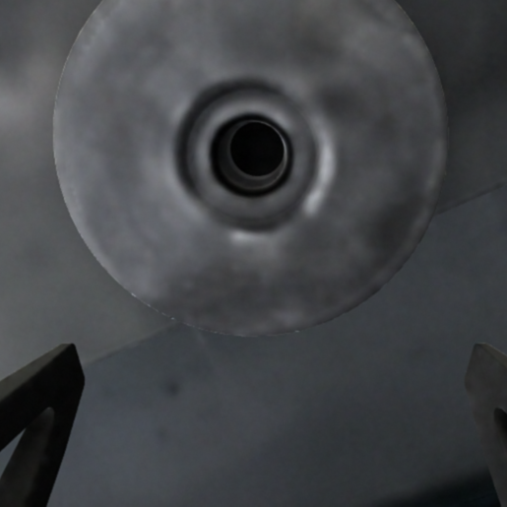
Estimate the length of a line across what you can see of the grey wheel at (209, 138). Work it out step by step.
Actual size ≈ 9.7 cm
Endpoints: (53, 138), (448, 138)
Size in the image = 448 - 53 = 395 px
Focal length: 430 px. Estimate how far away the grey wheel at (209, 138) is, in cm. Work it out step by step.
Depth = focal length * actual size / size in the image = 430 * 9.7 / 395 = 10.6 cm
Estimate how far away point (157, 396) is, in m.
0.801
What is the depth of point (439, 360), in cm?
78.3
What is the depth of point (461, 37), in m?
0.137
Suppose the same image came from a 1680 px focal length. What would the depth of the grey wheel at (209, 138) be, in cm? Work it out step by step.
Depth = focal length * actual size / size in the image = 1680 * 9.7 / 395 = 41.3 cm
